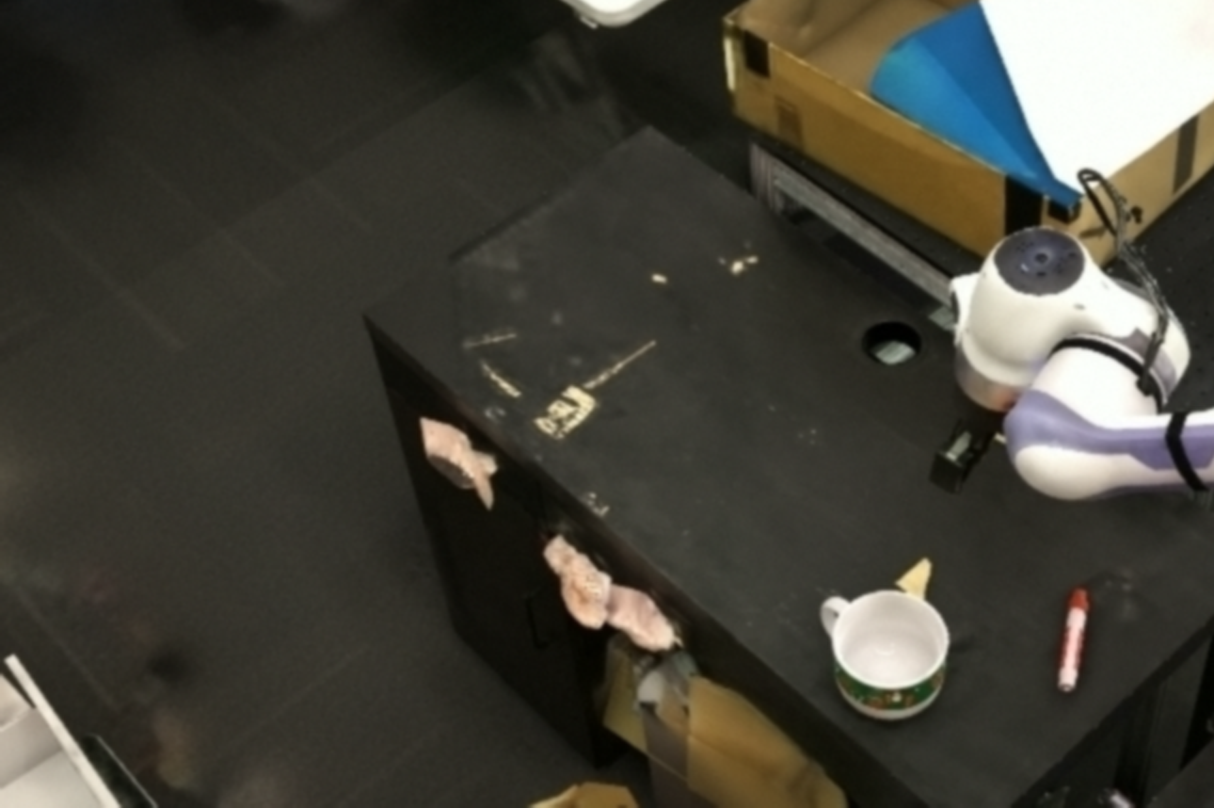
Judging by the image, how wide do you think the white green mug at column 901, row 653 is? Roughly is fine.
~0.1 meters

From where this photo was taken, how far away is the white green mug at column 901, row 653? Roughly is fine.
~2.1 meters

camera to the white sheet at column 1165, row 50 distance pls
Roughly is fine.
~2.3 meters

